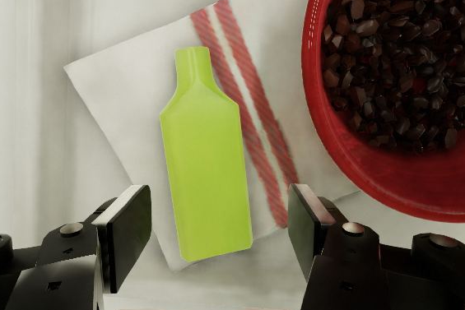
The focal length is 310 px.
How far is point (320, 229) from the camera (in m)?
0.085
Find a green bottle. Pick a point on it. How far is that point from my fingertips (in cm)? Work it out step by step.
Where the fingertips would meet: at (220, 206), depth ≈ 12.7 cm
Green bottle: at (225, 223), depth ≈ 16.9 cm
Ahead = object depth − fingertip depth = 16.9 − 12.7 = 4.2 cm
Right of the fingertips ≈ 0.1 cm
Down from the fingertips ≈ 2.0 cm
Total distance = √(ahead² + right² + down²) = √(4.2² + 0.1² + 2.0²) = 4.7 cm
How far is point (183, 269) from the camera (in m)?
0.197
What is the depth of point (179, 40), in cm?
16.9
